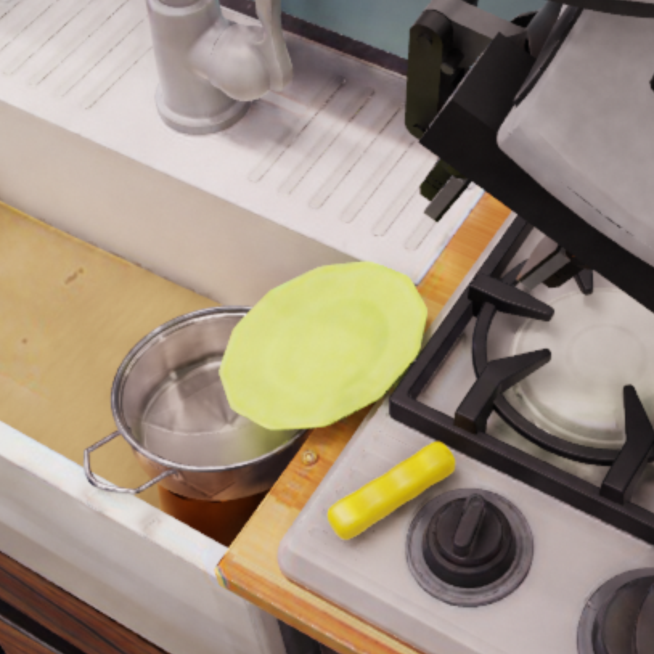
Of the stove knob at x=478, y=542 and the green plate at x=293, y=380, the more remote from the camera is the green plate.
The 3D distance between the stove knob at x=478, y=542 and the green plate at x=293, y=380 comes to 12.7 cm.
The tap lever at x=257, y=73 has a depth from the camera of 64.5 cm.
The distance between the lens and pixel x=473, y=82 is 32.6 cm.
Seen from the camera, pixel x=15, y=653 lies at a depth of 104.9 cm.
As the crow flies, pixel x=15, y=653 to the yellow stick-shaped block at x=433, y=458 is 60.6 cm.
